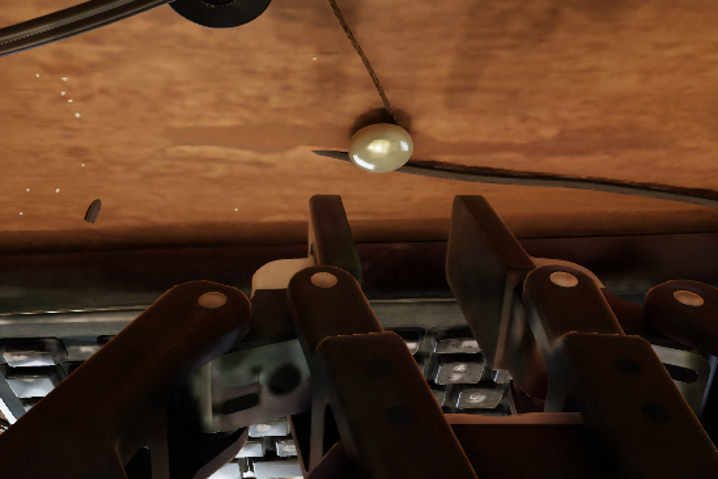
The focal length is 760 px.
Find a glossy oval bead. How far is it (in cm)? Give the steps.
Position in the image: (382, 149)
Edges: (348, 147), (413, 147)
Span in the image = 413 - 348 = 65 px
Actual span ~ 1.7 cm
Distance = focal length * actual span / span in the image = 760 * 1.7 / 65 = 19.9 cm
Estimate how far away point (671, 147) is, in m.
0.210
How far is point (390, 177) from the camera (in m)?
0.215
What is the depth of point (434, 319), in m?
0.220
